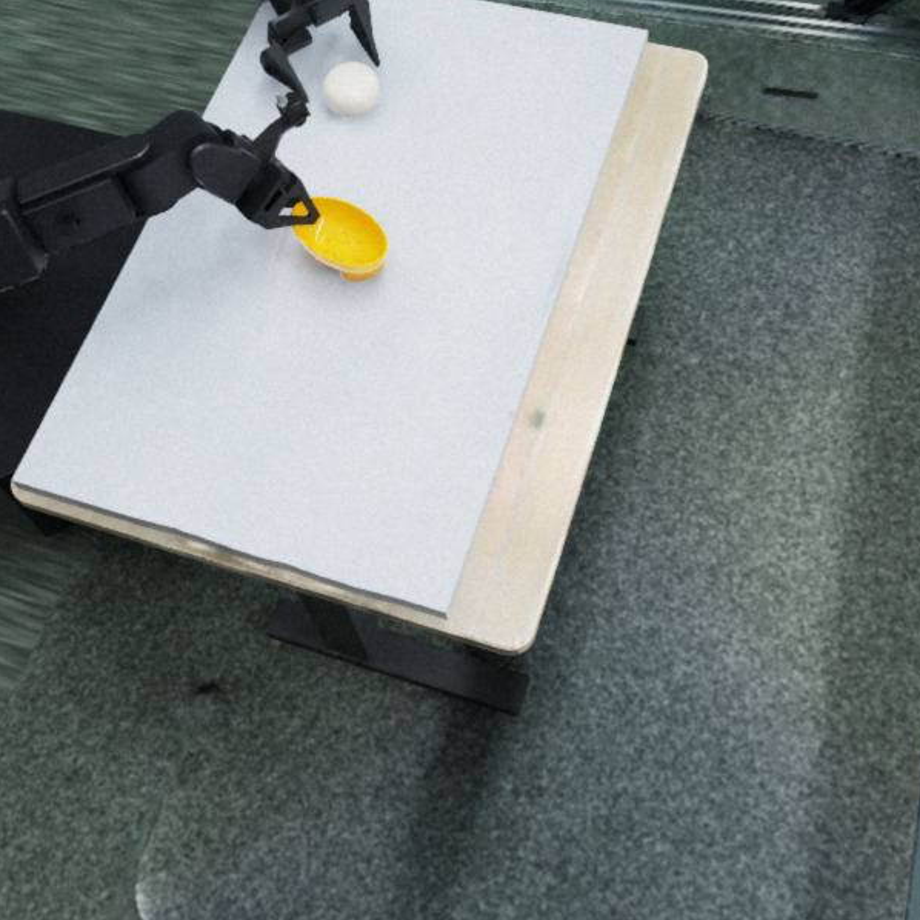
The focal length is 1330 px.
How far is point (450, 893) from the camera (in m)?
1.741
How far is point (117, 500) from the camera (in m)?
1.432
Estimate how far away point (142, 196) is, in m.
1.382
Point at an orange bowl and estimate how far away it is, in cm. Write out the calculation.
Position in the image: (343, 228)
Endpoints: (326, 266), (362, 209)
Span in pixels = √((362 − 326)² + (266 − 209)²) = 67 px
Actual span ≈ 8.0 cm
Distance = focal length × actual span / span in pixels = 1330 × 8.0 / 67 = 158.8 cm
